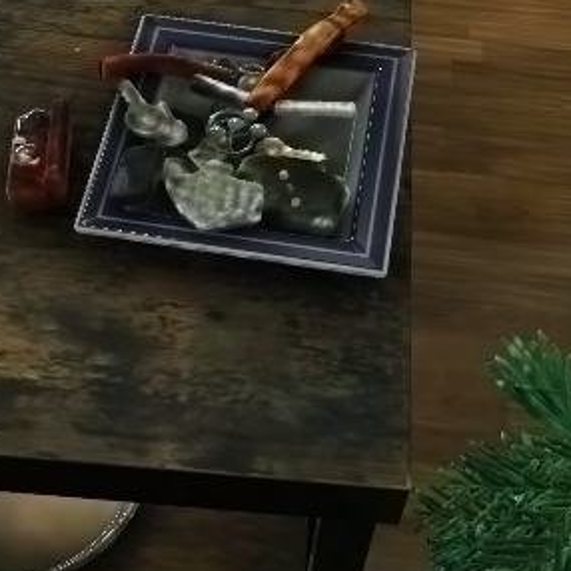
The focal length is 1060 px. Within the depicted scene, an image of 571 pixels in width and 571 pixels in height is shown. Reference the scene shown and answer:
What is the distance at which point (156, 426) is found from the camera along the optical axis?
42.4cm

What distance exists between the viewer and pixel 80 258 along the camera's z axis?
1.565 feet

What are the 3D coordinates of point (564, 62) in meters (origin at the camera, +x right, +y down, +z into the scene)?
(0.469, -0.375, 1.798)

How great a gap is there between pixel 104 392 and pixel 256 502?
3.02 inches

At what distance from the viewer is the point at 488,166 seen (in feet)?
5.342

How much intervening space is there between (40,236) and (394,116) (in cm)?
17.7

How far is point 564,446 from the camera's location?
0.754 metres

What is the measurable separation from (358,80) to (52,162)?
0.161 meters

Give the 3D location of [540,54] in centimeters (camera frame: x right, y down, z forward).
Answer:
(43.1, -39.0, 180.8)

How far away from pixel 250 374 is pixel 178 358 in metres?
0.031

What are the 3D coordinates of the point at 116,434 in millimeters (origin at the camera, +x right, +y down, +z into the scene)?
(-67, 60, 420)

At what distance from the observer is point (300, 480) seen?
16.23 inches

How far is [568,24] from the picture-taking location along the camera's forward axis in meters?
1.865

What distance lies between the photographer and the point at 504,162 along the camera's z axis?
163.6 centimetres

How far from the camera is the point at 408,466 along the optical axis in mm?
418

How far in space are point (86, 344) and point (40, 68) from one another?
0.183 metres

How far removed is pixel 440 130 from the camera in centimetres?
167.4
